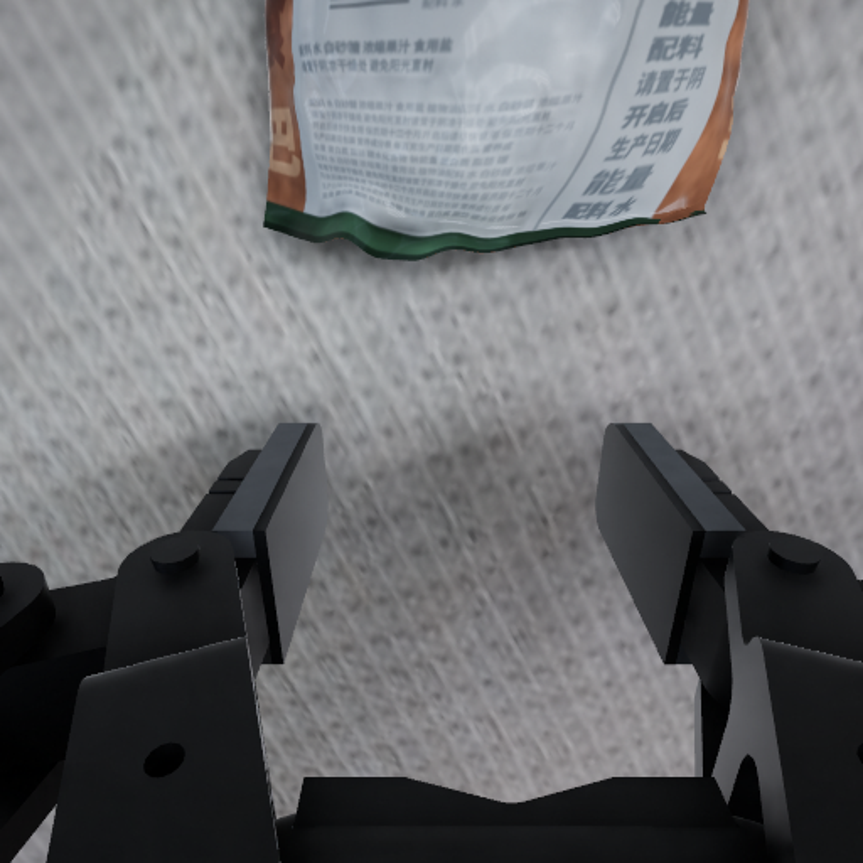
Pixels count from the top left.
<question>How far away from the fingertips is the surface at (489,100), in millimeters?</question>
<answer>About 66 mm</answer>
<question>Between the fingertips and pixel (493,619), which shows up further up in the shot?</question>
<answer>The fingertips</answer>
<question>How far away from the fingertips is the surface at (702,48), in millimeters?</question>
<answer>About 88 mm</answer>
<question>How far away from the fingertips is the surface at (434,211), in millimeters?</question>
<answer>About 52 mm</answer>
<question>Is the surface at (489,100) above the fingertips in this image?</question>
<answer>Yes</answer>
